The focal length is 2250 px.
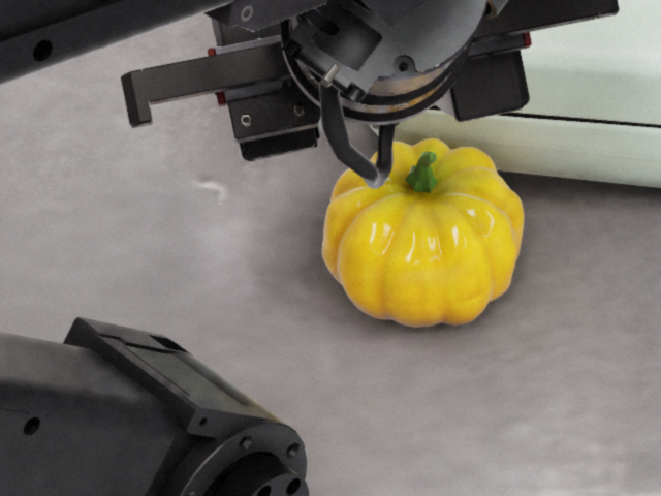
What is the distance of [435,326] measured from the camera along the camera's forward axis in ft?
3.050

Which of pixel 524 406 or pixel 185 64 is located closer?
pixel 185 64

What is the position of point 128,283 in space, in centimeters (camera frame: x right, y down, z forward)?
(-8.6, 1.5, 96.2)

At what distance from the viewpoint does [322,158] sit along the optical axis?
39.79 inches

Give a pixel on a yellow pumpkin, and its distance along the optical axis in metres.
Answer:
(438, 211), 0.898 metres

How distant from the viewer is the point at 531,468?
87.0cm

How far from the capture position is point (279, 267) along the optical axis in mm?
962

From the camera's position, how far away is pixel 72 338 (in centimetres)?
70.8

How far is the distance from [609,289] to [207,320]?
0.168 metres

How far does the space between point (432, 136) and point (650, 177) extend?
0.093 metres

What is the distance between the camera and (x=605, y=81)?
914 mm

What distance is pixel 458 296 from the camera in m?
0.901

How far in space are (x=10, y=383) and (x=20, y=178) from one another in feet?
1.324

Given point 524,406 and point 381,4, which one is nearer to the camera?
point 381,4

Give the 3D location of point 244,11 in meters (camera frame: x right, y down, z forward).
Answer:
(-0.023, -0.063, 0.605)

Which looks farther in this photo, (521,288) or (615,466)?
(521,288)

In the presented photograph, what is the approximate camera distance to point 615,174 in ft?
3.103

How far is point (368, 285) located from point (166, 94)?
0.164 metres
